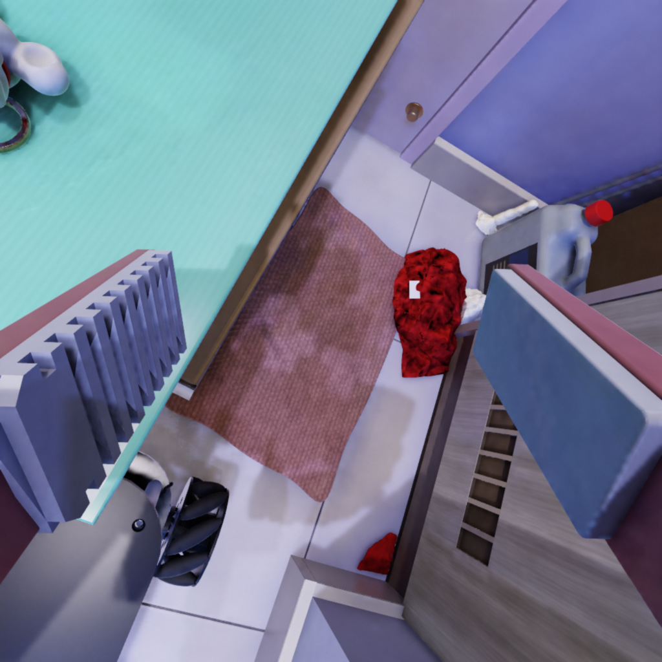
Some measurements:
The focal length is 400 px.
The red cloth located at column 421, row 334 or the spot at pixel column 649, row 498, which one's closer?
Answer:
spot at pixel column 649, row 498
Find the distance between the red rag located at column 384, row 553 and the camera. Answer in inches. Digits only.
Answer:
30.6
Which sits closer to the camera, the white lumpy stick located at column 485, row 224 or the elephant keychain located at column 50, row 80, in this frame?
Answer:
elephant keychain
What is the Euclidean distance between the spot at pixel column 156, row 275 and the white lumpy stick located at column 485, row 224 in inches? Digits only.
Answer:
41.3
